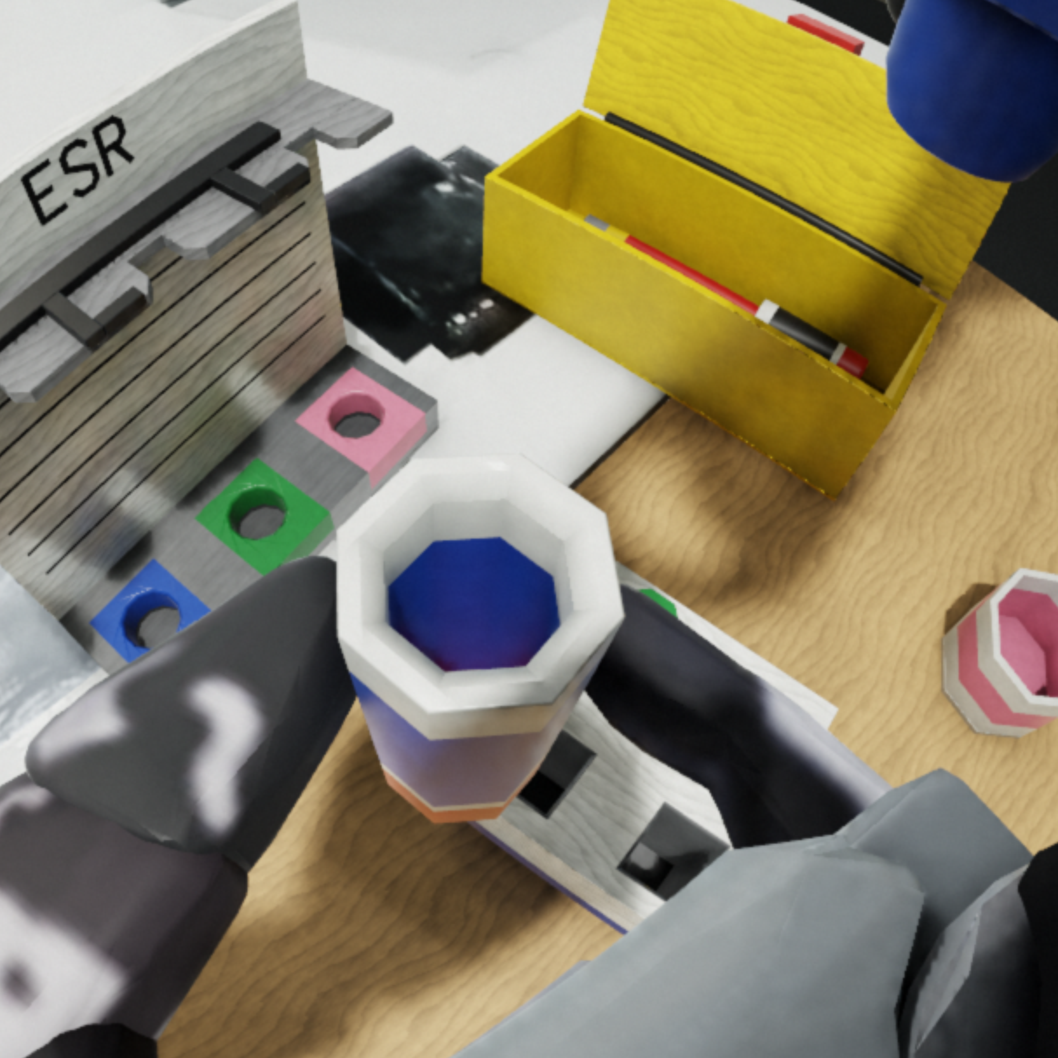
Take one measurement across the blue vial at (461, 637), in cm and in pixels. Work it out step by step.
Actual span ~ 1.9 cm
Opposite edges: (340, 645), (616, 629)
Apparent span = sqrt((616 - 340)**2 + (645 - 629)**2) = 276 px
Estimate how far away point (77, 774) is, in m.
0.06
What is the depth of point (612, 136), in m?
0.40
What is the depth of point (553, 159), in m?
0.41
